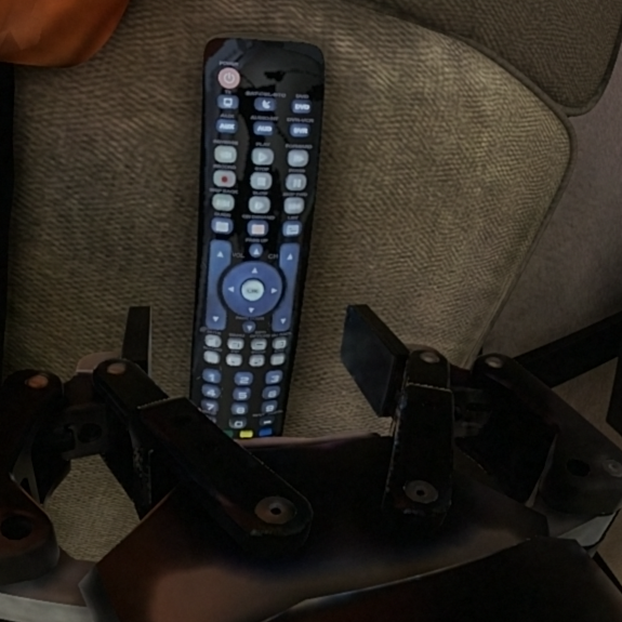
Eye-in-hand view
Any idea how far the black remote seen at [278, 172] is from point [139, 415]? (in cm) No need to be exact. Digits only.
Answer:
13
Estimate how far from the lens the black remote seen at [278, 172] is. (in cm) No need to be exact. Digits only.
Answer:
19
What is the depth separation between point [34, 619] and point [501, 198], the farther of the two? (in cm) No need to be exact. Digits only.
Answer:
21
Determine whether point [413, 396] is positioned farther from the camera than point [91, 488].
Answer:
nope
